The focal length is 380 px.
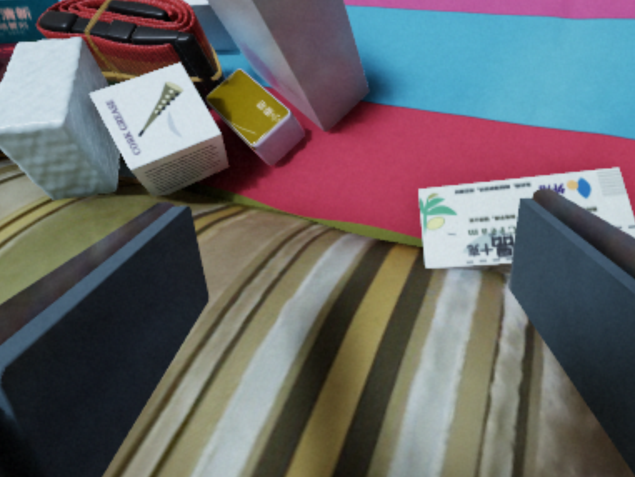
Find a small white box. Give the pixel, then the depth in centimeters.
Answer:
(162,124), 16.7 centimeters

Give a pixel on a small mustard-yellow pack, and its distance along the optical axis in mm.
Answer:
(270, 115), 183 mm

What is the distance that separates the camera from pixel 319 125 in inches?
7.68

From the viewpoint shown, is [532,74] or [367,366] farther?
[532,74]

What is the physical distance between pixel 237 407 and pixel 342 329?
35 millimetres

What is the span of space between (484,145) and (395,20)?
0.304 ft

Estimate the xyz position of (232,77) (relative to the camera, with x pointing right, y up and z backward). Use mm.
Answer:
(-43, 84, -198)

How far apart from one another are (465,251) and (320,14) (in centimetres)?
10.6

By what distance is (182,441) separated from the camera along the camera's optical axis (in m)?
0.108

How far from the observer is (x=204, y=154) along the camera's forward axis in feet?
0.589

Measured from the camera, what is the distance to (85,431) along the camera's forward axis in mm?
49

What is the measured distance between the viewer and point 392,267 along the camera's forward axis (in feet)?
0.455

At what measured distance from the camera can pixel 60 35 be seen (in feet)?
0.604

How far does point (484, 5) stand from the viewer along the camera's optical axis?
189 millimetres

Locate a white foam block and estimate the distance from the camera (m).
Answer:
(54,87), 0.160 m

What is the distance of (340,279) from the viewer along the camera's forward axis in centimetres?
13.4

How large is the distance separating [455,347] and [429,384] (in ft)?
0.047

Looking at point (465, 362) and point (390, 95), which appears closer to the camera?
point (465, 362)

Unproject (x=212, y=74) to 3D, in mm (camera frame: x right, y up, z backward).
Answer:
(-52, 83, -193)

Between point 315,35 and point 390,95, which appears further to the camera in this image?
point 390,95
